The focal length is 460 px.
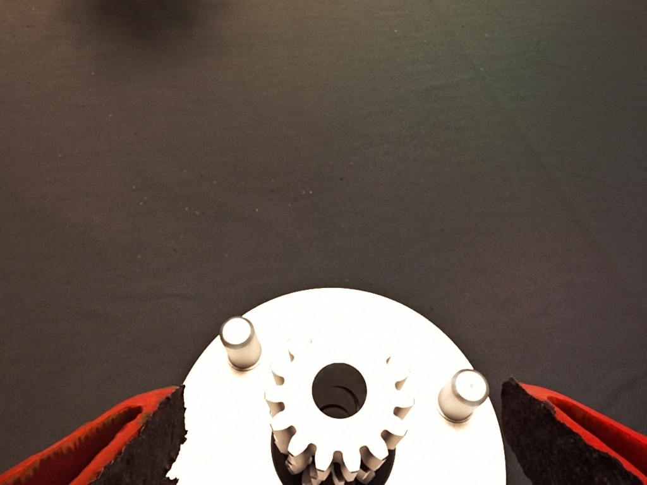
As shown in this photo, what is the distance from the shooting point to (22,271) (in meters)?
0.236

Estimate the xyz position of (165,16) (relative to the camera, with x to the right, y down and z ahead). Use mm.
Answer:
(-124, -177, 357)

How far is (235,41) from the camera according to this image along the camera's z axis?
1.115ft

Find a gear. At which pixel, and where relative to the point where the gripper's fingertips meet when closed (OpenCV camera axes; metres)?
(321, 359), offset (-0.005, -0.003, 0.042)

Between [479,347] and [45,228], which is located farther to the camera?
[45,228]

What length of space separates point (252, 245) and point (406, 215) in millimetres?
87

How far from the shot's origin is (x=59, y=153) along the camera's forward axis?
0.280 metres

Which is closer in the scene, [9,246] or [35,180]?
[9,246]

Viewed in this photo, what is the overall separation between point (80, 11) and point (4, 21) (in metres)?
0.057

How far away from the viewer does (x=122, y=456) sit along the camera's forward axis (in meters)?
0.062

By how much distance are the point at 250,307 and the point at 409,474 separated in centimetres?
10.2

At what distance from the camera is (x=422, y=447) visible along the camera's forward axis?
184mm

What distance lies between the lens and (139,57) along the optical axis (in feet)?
1.082

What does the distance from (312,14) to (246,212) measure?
0.643ft

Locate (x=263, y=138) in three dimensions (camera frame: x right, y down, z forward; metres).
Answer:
(-0.038, -0.065, 0.287)

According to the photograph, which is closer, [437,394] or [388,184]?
[437,394]

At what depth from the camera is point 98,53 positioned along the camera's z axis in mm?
332

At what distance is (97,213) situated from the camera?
0.256m
